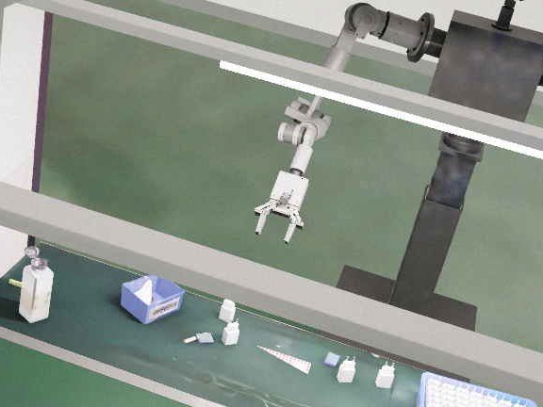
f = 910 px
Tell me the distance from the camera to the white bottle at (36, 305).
2.40 meters.
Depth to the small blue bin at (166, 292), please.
2.64 meters.
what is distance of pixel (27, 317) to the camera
2.42 meters.
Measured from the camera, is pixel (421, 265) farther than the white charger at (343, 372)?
Yes.
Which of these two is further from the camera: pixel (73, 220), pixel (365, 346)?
Pixel (365, 346).
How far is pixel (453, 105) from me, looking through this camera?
2.04 meters.
